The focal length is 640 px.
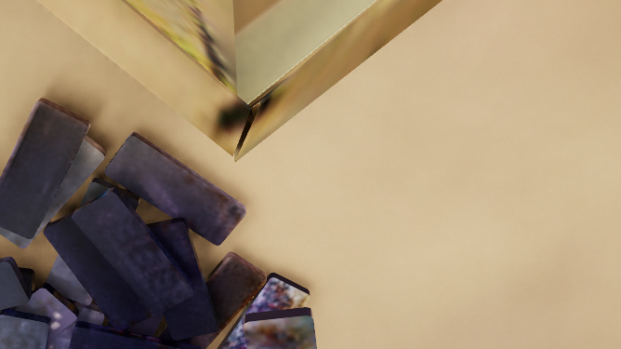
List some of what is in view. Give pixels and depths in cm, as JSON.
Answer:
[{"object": "dark rectangular block", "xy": [44, 163], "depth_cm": 12.0}]

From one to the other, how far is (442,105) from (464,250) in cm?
3.4

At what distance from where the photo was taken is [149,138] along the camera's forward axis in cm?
12.5

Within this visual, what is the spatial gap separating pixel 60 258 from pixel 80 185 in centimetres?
1.7

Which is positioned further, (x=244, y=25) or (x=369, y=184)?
(x=369, y=184)

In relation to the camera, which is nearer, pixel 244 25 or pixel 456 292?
pixel 244 25

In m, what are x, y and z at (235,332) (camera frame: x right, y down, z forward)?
(-0.017, 0.035, 0.142)

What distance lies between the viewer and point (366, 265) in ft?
0.461

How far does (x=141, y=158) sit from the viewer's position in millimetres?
124

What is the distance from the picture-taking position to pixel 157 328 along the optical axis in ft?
0.468

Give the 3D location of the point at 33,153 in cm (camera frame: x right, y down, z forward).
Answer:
(-5.2, -0.4, 11.9)

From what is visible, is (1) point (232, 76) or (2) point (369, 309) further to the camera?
(2) point (369, 309)

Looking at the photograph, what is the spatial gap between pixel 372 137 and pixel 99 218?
0.056 meters

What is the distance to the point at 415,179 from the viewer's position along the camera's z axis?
13.3 cm

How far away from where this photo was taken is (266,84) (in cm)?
5.3

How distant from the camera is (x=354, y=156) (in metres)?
0.130

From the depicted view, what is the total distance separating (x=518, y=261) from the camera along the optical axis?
143 millimetres
